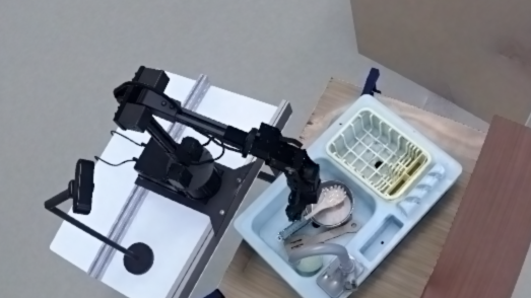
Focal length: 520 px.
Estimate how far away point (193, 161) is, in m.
1.069
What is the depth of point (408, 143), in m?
1.009
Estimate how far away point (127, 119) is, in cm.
77.3
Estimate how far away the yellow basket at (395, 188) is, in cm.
108.0
